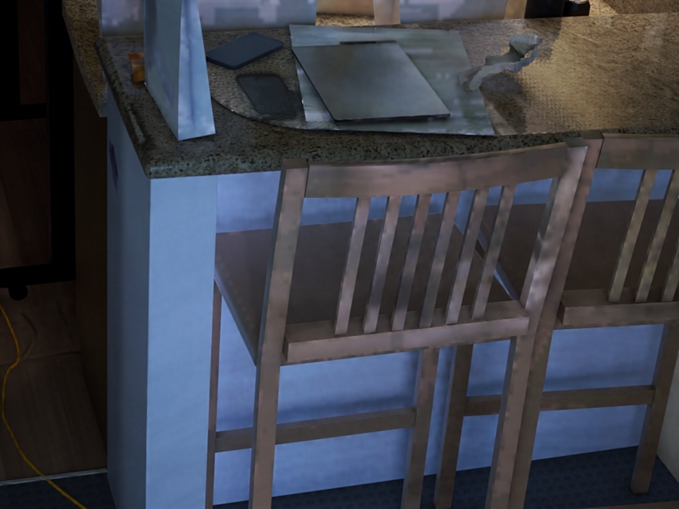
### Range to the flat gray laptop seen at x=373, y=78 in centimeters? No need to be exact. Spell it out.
Two hundred sixty-eight centimetres

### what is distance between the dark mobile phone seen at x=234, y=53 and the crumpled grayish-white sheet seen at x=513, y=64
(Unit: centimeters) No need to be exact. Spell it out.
Forty-eight centimetres

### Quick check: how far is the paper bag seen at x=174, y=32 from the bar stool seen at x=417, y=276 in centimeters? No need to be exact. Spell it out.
Sixty-one centimetres

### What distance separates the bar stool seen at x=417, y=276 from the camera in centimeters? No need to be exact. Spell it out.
Two hundred seventy centimetres

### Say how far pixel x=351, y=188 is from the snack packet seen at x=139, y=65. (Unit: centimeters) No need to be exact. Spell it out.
Fifty-eight centimetres

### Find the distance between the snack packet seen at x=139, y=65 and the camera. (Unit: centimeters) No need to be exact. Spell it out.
Two hundred sixty-six centimetres

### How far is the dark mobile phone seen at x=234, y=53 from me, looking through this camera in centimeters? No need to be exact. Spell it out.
Two hundred seventy-five centimetres

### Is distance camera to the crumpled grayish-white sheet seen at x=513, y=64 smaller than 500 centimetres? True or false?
True

